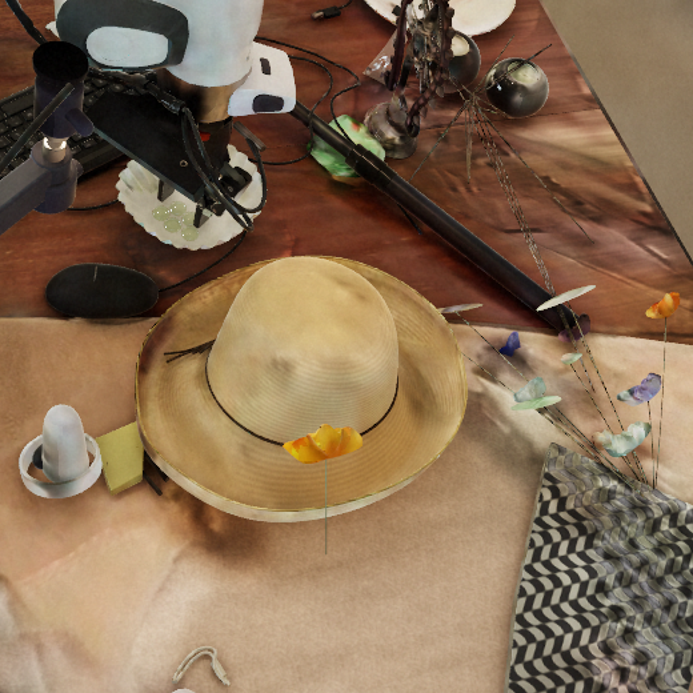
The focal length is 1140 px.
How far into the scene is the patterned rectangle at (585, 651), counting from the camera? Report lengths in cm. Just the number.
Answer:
103.9
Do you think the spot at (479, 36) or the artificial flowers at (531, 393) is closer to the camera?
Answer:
artificial flowers at (531, 393)
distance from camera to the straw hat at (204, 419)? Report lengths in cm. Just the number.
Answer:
104.0
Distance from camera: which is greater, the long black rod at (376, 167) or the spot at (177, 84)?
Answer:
long black rod at (376, 167)
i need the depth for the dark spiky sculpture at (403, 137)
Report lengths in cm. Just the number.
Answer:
133.8
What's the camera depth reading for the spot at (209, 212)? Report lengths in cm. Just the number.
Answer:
119.3
